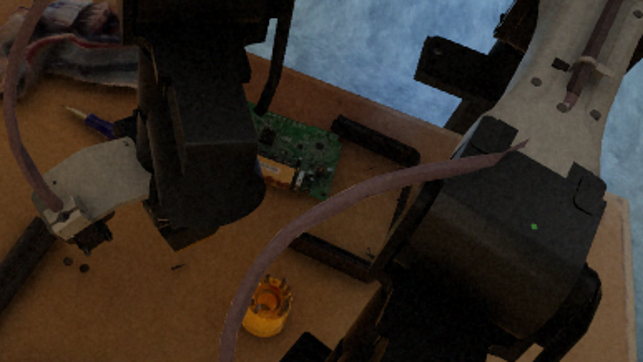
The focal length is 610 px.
> Give the depth of the spot at pixel 560,108 relative to the camera.
30.4 centimeters
> how about the spot at pixel 235,163, is it farther than 53 centimeters from the camera
nope
> Nearer to camera: the long black antenna at pixel 45,238, or the spot at pixel 233,168?
the spot at pixel 233,168
> camera to the spot at pixel 608,27 distance pls
32.7 centimeters
